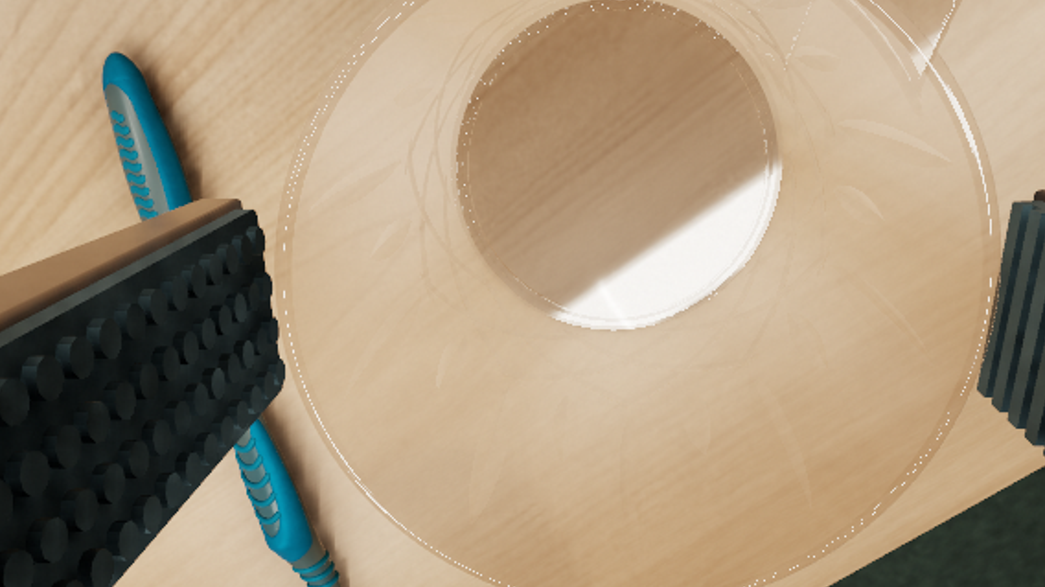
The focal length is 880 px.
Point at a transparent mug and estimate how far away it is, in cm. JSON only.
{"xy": [722, 192], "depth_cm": 18.3}
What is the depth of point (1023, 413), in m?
0.09
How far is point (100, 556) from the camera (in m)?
0.07
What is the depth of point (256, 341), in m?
0.10
